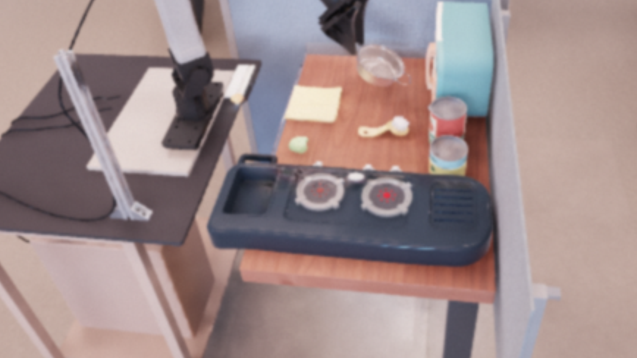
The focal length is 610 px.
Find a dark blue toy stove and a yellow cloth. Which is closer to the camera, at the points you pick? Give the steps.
Dark blue toy stove: pixel (253, 201), depth ≈ 105.1 cm
Yellow cloth: pixel (325, 103), depth ≈ 125.1 cm
Compare the depths: 105.1 < 125.1
Closer: dark blue toy stove
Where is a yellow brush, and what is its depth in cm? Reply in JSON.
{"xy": [399, 122], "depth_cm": 116.2}
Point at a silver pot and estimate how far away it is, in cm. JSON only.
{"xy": [369, 60], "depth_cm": 126.1}
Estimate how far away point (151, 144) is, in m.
1.197
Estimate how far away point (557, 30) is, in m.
2.696
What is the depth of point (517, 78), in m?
2.450
